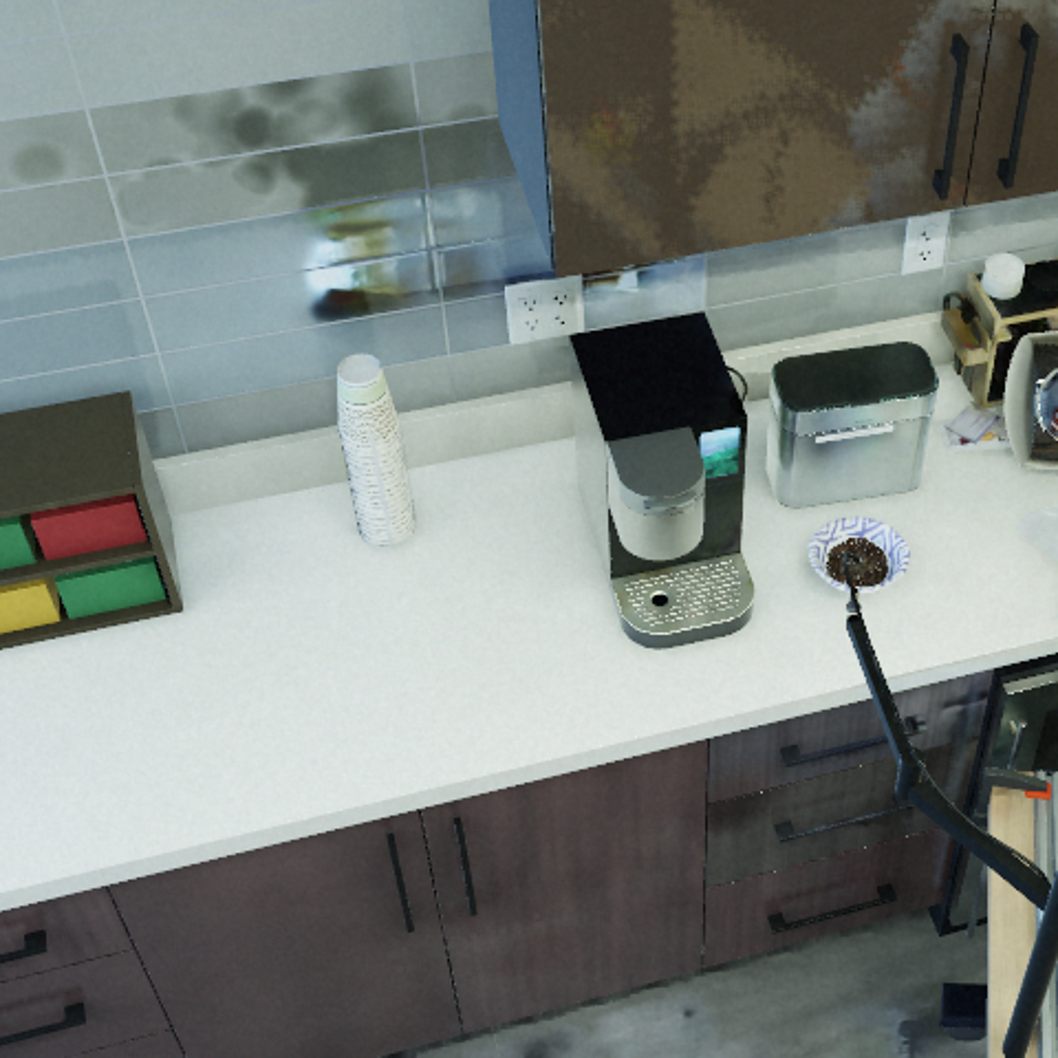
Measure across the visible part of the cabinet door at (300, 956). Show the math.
Actual span ≈ 41.5 cm
Edges: (156, 992), (440, 922)
Span in pixels = √((440 − 156)² + (992 − 922)²) = 292 px
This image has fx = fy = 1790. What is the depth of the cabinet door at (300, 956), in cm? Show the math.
Distance from the camera = focal length × actual span ÷ span in pixels = 1790 × 41.5 ÷ 292 = 254.4 cm
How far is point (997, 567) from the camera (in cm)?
274.0
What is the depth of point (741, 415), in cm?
247.2
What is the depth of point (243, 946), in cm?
259.2
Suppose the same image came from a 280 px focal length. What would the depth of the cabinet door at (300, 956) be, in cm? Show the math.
Distance from the camera = focal length × actual span ÷ span in pixels = 280 × 41.5 ÷ 292 = 39.8 cm
